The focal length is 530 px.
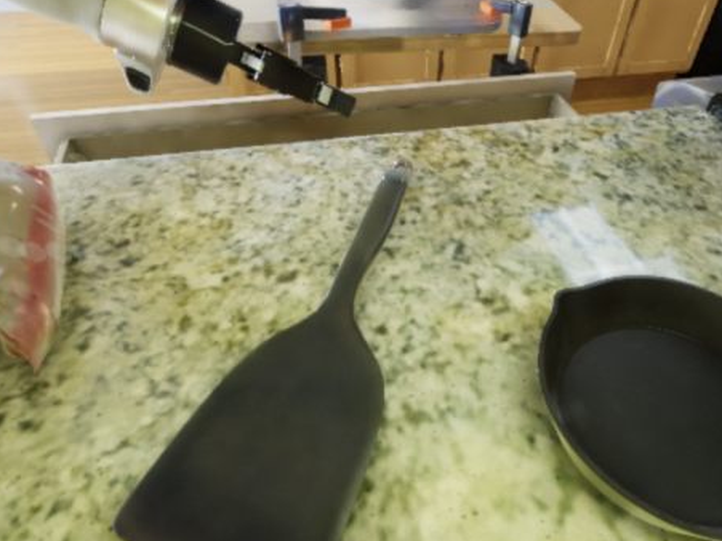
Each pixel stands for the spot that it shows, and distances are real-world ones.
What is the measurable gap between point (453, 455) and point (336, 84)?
215.2 centimetres

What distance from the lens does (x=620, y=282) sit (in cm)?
31.7

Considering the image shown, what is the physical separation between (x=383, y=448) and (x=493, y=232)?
0.646 ft

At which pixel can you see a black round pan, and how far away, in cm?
(706, 442), 26.8 cm

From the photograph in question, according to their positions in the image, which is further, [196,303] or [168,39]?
[168,39]

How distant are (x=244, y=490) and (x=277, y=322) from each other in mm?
118

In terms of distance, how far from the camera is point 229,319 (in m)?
0.35

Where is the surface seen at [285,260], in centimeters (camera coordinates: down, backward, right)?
(-0.7, -38.8, -5.3)

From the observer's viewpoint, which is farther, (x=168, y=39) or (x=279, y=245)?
(x=168, y=39)

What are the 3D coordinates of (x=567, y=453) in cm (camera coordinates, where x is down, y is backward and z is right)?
(9.7, -27.3, 11.0)

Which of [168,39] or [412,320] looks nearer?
[412,320]

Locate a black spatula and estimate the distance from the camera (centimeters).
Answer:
(255, 450), 26.9 centimeters

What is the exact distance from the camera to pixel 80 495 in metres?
0.27

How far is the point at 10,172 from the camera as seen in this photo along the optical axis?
38.6 cm

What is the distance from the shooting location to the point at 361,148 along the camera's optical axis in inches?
19.52

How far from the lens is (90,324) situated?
1.150 ft

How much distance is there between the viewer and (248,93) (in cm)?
218.3

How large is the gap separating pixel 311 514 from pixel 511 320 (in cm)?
17.3

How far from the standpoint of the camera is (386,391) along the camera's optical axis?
1.003 ft
